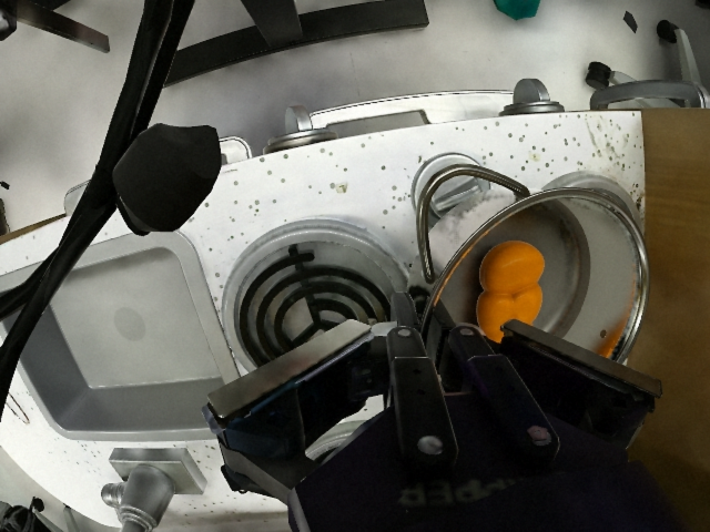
What side-to-side motion aligns the claw with the tap lever near 112,489, in centimeters?
25.6 cm left
Hand frame: the tap lever near 112,489's up/down offset from the tool axis, in centimeters?
20.5 cm down
Is the separation between the oven knob near 297,126 and the tool tip below 20 cm? Write 1 for yes and 0 for no.
1
